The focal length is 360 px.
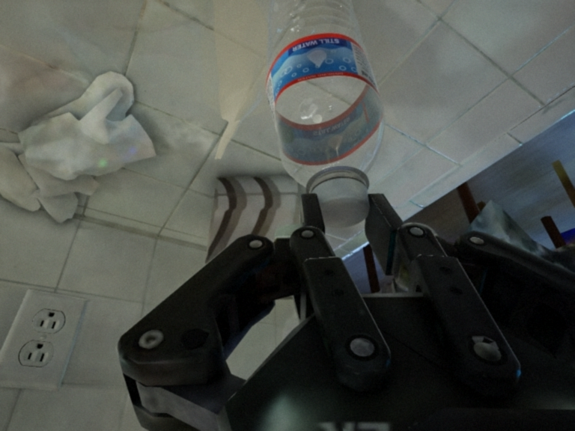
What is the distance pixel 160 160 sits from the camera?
0.447m

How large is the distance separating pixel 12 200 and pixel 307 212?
50.1 centimetres

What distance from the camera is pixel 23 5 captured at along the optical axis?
295 mm

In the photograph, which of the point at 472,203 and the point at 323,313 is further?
the point at 472,203

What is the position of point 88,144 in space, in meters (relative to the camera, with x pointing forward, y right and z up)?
(0.377, -0.209, 0.075)

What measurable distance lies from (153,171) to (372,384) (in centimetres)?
44.6

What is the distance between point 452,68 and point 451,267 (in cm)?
32.7

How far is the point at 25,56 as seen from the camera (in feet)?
1.085

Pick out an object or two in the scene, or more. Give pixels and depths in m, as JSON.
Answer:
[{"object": "crumpled white tissue", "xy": [75, 126], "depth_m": 0.376}, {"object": "clear water bottle", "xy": [333, 132], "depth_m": 0.170}]

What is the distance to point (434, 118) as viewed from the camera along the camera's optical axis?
0.409m

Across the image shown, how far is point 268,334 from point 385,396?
56.5cm

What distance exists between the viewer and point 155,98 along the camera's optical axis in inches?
14.67

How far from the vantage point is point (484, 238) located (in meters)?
0.123

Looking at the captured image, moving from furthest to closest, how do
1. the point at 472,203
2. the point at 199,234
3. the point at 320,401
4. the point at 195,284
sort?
the point at 472,203 > the point at 199,234 > the point at 195,284 > the point at 320,401

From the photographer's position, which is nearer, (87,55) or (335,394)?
(335,394)

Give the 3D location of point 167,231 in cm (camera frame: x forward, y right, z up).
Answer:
(57.9, -19.4, -2.6)

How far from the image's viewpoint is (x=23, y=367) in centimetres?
40.8

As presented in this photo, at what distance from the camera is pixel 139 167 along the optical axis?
45.5 cm
